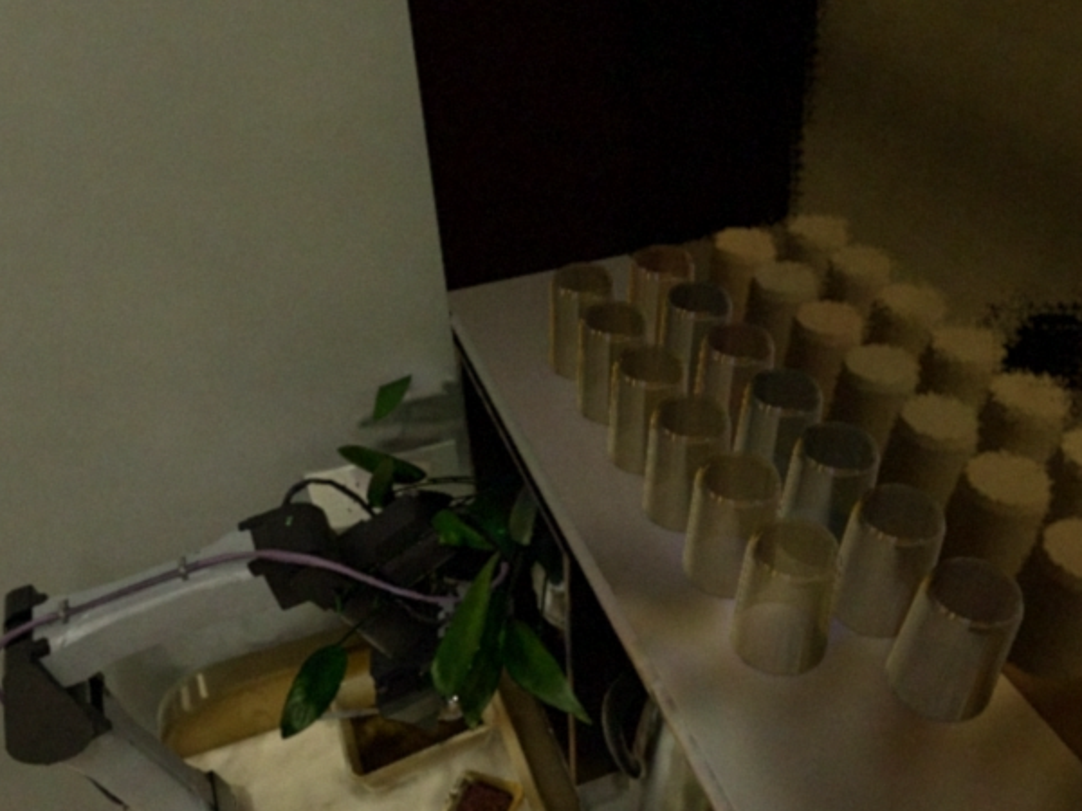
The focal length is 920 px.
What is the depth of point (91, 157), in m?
0.767
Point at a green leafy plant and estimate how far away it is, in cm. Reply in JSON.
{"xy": [471, 649], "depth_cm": 72.8}
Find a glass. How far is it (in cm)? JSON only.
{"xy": [805, 599], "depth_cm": 55.5}
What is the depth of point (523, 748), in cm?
105.4
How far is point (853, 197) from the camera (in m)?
0.614
